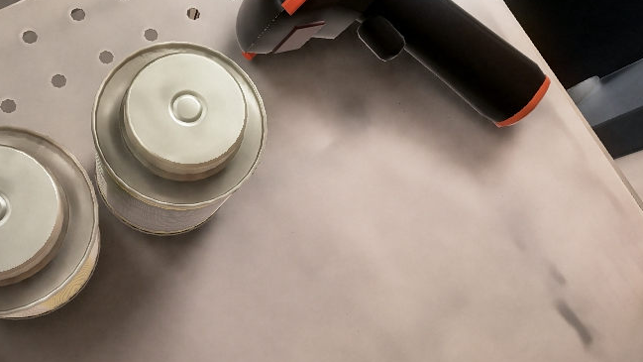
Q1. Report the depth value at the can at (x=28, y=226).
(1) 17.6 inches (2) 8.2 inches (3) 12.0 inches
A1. 2

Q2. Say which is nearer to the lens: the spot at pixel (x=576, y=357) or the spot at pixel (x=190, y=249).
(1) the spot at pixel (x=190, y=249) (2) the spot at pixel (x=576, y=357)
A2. 1

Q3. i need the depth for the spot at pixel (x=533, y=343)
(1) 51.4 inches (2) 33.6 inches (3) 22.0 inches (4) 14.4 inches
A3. 4

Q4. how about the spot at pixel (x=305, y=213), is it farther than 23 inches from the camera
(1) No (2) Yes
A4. 1

